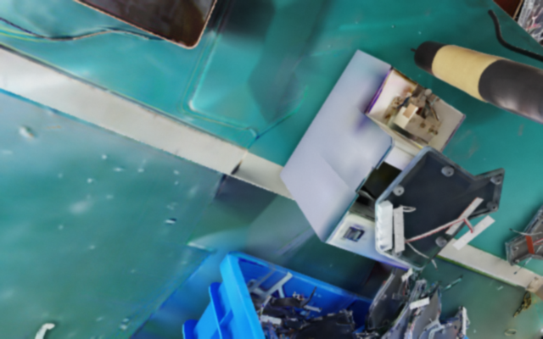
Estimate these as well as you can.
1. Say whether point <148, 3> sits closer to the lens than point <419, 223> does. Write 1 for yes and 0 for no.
1
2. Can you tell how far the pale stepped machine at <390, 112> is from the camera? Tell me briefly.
The camera is separated from the pale stepped machine at <390, 112> by 17.7 in.
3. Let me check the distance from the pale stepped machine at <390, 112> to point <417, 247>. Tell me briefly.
Between the pale stepped machine at <390, 112> and point <417, 247>, the distance is 6.0 in.
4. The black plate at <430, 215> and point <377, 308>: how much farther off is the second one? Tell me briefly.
The depth gap between the black plate at <430, 215> and the farther point <377, 308> is 7.6 in.
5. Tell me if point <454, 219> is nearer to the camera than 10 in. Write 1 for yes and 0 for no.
0
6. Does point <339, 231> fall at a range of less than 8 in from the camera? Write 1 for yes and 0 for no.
0
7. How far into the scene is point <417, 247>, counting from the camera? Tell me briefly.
Measured from the camera, point <417, 247> is 18.2 in away.
